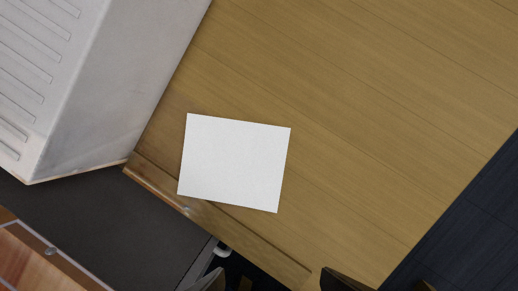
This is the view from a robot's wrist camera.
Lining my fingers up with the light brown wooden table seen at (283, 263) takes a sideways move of 0.027 metres to the right.
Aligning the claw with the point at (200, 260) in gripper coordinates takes 0.075 metres to the left and 0.122 metres down.
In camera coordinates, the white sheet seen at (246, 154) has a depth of 0.278 metres.
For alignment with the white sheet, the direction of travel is left.
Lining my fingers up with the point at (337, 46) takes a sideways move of 0.088 metres to the right.
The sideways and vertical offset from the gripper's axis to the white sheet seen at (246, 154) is 0.023 metres to the left and 0.022 metres down.
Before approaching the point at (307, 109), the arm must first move 0.055 metres to the right and 0.036 metres up.
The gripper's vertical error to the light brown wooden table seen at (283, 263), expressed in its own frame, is 0.161 metres down.
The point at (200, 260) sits 0.178 metres from the gripper's fingertips.
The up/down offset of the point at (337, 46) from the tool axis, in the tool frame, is 0.109 metres up.
